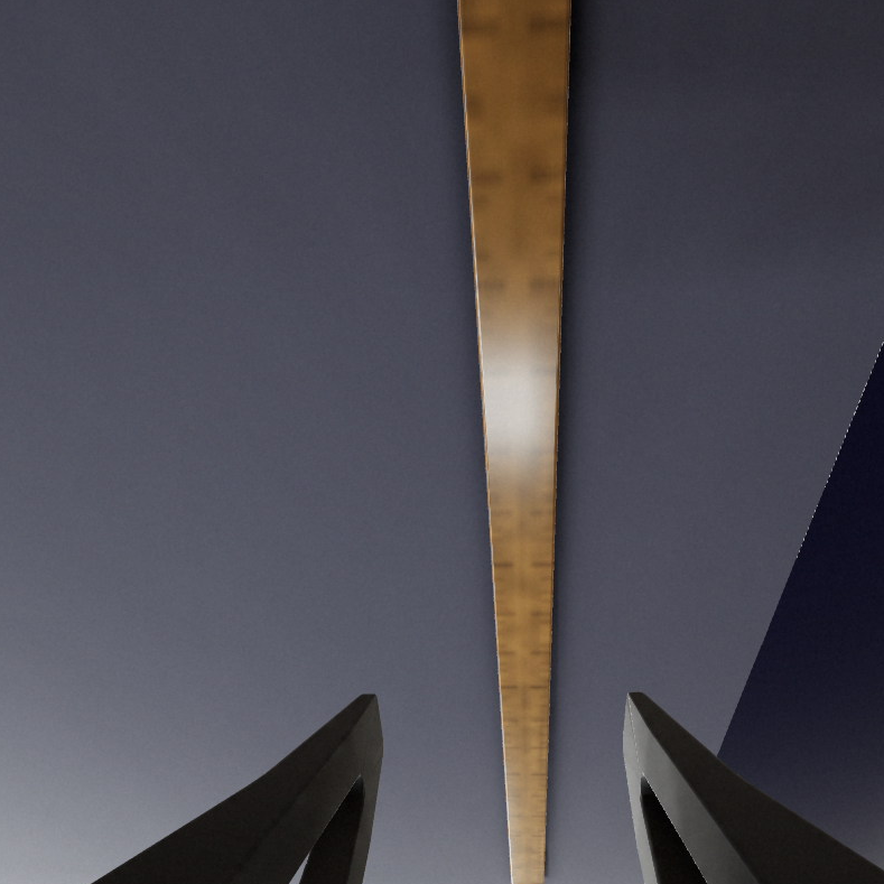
Pixel (213,664) lies to the gripper's left.
The vertical component of the long wooden ruler at (505,197)'s offset from the gripper axis, in the wrist image, is 94 mm up.
Along where the gripper points, the separation between its tips and the long wooden ruler at (505,197) is 73 mm.
The fingertips would come level with pixel (213,664) after a forward move of 127 mm.
I need to move sideways to line up with pixel (478,90), and the move is 6 mm left.
According to the wrist camera, pixel (478,90) sits relative to the claw's center line at 114 mm up.
